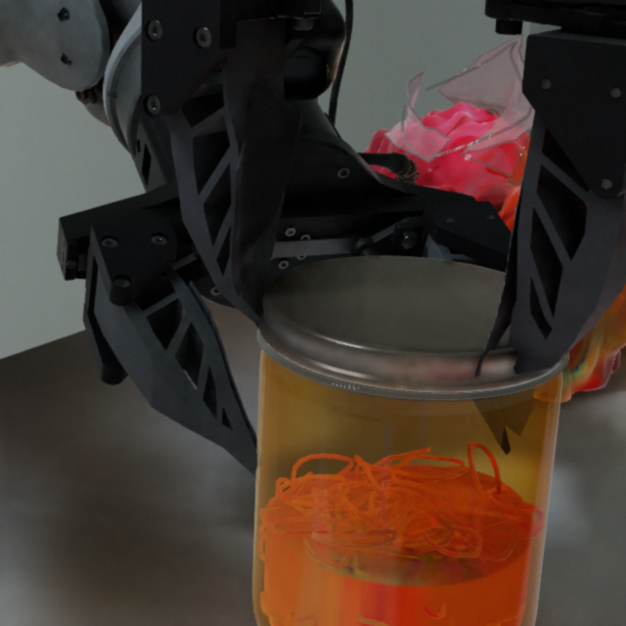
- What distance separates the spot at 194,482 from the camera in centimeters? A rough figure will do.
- Roughly 47cm.
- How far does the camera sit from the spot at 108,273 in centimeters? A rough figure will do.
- Roughly 39cm.
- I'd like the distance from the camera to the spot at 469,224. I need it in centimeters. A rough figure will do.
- Roughly 44cm.
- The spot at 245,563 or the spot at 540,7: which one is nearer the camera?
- The spot at 540,7.
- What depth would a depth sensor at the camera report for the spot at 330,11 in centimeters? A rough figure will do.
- Roughly 42cm.
